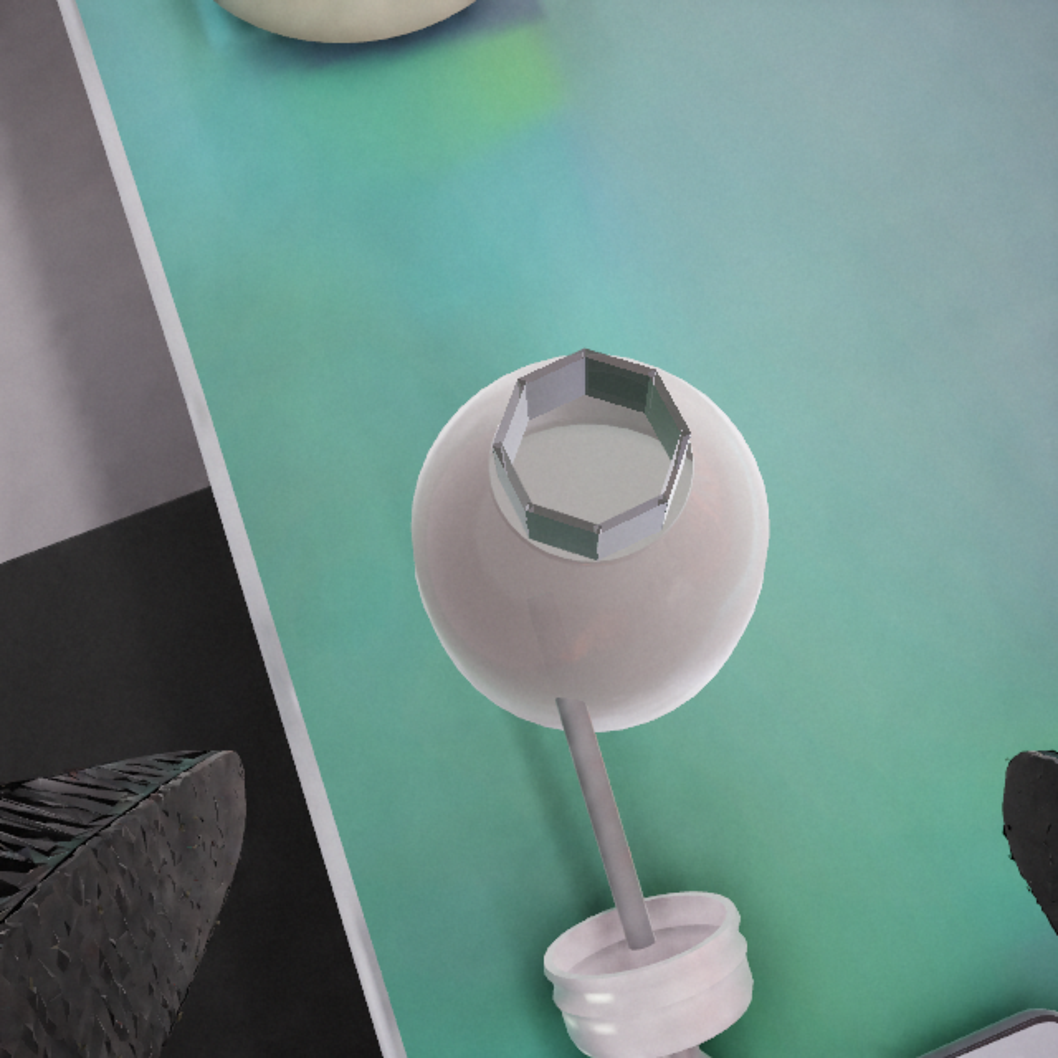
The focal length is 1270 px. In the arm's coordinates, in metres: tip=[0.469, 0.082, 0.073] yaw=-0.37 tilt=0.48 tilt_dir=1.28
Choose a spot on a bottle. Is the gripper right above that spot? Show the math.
Bottle: pixel (609, 569)
Going straight down, the gripper lands at: (604, 801)
Offset right in the picture ≈ 0.001 m
Offset up in the picture ≈ 0.033 m
Picture right, in the arm's axes = (cos(yaw), sin(yaw)) = (cos(-0.37), sin(-0.37)) = (0.932, -0.362)
Picture up, in the arm's axes = (-sin(yaw), cos(yaw)) = (0.362, 0.932)
Move = offset right * picture right + offset up * picture up = 0.001 * (0.932, -0.362) + 0.033 * (0.362, 0.932) = (0.013, 0.030) m
Goal = tip + move = (0.469, 0.082) + (0.013, 0.030) = (0.482, 0.112) m
Distance to move = sqrt(0.013^2 + 0.030^2) = 0.033 m
Lined up (within 0.02 m)? 0.033 >= 0.02, so no
